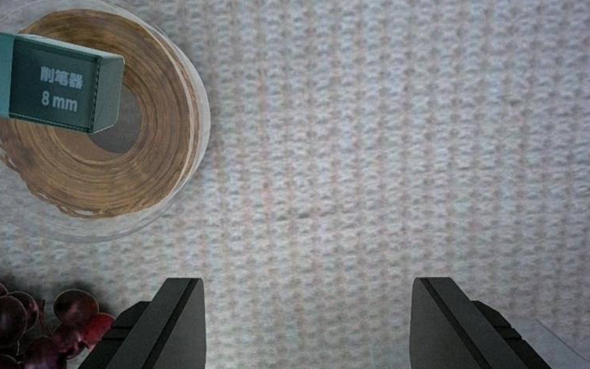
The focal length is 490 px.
How far from the camera would you say the small green box at pixel (x=46, y=85) is?
Answer:
13.9 cm.
What's the camera depth reading for the spot at (x=393, y=292)?
Answer:
25.5 cm.
the spot at (x=404, y=310) further than 60 cm from cam
Answer:
Nope.
Estimate how far from the lens the spot at (x=371, y=267) is.
Answer:
25.1 cm.
Find the distance between the spot at (x=68, y=257) and the small green box at pixel (x=46, y=85).
Answer:
13.5 cm.
The spot at (x=290, y=279) to the spot at (x=404, y=310), how far?
Answer:
6.3 cm.
Guess how far the spot at (x=437, y=60) is from the lens.
Answer:
22.5 cm.
